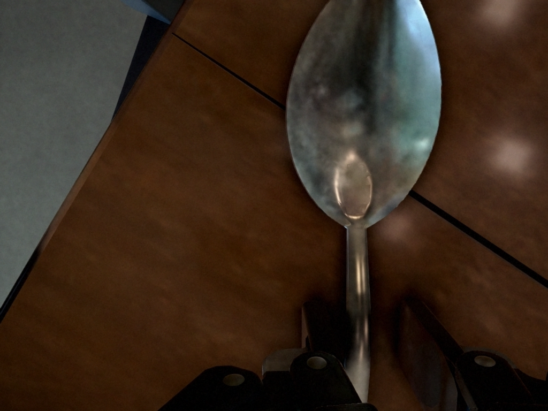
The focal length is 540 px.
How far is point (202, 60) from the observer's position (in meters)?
0.151

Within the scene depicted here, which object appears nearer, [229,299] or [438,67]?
[438,67]

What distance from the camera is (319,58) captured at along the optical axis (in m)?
0.139

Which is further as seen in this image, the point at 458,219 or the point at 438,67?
the point at 458,219

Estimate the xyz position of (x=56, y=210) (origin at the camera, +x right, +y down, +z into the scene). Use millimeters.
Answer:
(-379, 9, 934)

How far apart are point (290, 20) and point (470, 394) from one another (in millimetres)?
105

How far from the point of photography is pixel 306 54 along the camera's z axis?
0.136 m

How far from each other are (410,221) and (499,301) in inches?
1.52

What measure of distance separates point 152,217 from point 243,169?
0.031m

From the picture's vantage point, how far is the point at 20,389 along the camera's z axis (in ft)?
0.560

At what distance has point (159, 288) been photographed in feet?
0.539

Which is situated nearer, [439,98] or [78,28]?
[439,98]

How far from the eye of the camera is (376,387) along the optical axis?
6.77 inches

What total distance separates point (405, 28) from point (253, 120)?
0.158 ft

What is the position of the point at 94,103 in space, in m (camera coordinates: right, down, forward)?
(-0.300, -0.172, 0.896)

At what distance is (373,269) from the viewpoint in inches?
6.45

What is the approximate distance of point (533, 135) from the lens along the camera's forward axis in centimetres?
15.6
